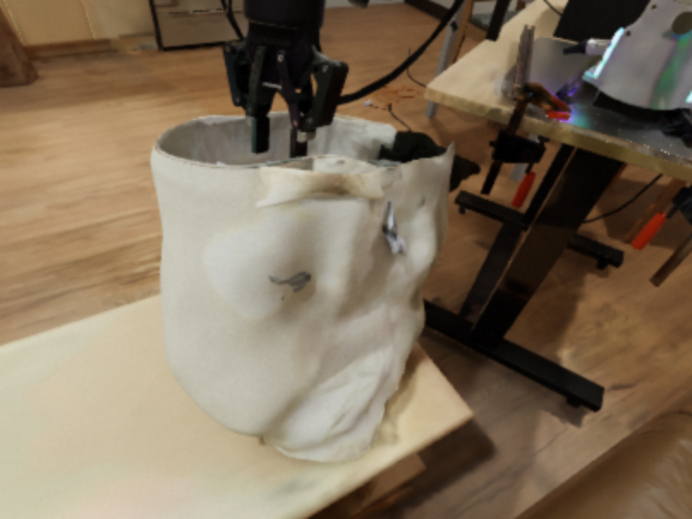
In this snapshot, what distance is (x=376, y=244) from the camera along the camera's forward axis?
0.507 m

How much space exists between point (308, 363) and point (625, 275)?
5.311 feet

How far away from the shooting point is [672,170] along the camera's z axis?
698mm

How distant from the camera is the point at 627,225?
1.898 meters

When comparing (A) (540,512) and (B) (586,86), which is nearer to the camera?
(A) (540,512)

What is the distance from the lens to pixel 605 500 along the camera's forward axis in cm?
60.7

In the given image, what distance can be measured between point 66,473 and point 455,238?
150.7 cm

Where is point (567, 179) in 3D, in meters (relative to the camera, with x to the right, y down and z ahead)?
(0.442, -0.153, 0.846)

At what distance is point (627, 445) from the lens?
72.3 centimetres

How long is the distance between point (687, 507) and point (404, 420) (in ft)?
1.414

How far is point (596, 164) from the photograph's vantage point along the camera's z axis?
2.640ft

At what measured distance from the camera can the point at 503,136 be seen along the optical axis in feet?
2.543

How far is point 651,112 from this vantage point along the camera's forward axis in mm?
757

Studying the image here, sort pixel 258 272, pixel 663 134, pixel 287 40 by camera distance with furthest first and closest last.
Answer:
pixel 663 134 > pixel 258 272 > pixel 287 40

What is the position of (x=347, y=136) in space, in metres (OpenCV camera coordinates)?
(0.000, -0.217, 0.752)

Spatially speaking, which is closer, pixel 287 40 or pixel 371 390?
pixel 287 40

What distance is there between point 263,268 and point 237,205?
0.239 feet
